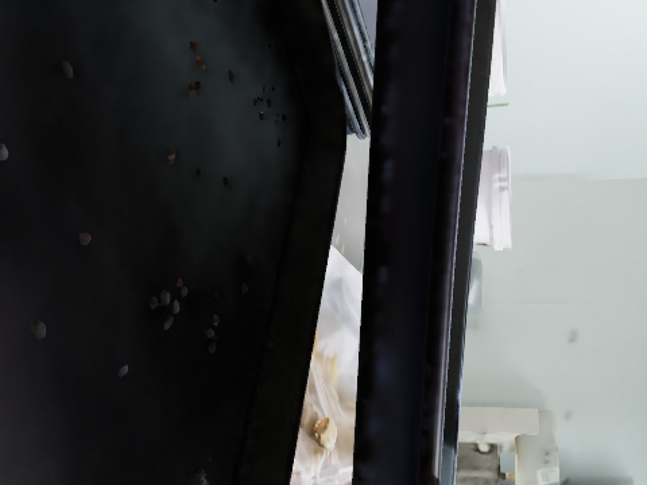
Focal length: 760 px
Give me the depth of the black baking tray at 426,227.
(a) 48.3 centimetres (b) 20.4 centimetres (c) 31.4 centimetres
b
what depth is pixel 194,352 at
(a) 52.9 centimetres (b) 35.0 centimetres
b
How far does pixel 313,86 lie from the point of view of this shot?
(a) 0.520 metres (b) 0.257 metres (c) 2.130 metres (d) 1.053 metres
a
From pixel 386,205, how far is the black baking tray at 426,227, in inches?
0.5 inches
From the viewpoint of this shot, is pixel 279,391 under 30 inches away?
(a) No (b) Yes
b
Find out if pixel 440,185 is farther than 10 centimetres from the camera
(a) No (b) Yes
b
